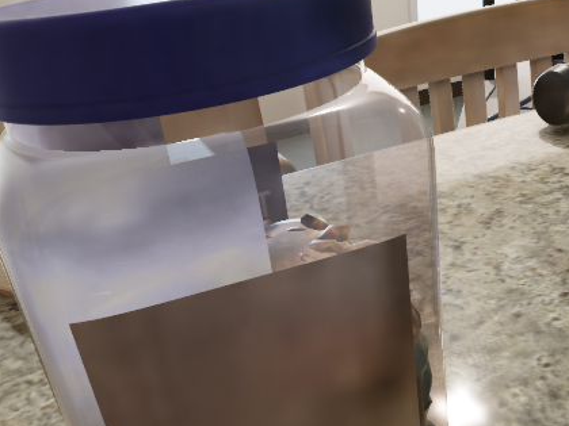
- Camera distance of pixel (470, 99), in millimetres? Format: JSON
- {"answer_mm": 746}
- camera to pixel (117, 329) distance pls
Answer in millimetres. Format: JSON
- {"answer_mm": 157}
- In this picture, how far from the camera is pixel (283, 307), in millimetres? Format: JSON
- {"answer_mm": 167}
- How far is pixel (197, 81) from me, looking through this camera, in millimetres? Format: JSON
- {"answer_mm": 145}
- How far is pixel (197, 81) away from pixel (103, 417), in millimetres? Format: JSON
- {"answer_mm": 88}
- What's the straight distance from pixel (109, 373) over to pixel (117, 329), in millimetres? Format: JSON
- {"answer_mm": 13}
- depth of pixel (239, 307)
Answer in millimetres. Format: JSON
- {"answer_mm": 163}
